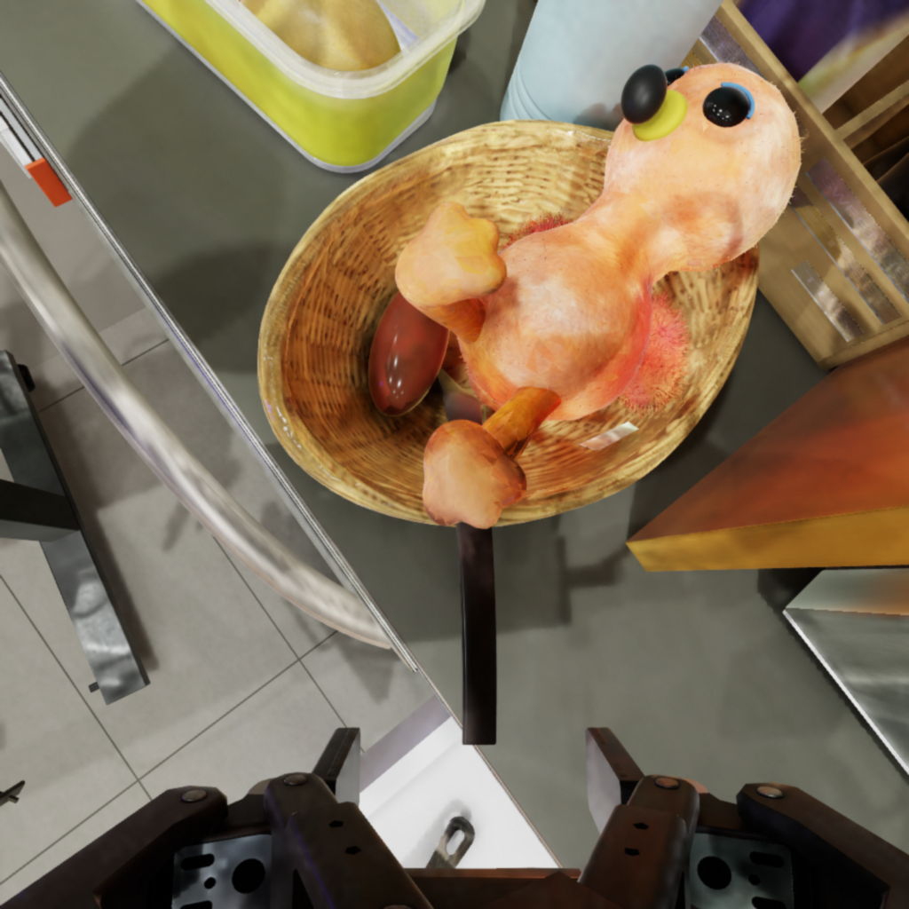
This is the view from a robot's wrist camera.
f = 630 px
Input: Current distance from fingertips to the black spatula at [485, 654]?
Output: 2.1 in
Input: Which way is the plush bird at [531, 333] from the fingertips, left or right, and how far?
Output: 0.8 in right
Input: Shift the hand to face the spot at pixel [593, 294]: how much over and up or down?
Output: 1.8 in right, 5.8 in up
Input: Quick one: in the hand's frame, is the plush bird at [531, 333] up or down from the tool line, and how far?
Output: 5.1 in up
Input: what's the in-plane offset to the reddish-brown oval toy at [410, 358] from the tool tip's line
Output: 1.0 in left, 5.4 in up
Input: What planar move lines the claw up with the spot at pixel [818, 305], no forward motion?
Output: 7.6 in right, 7.2 in up
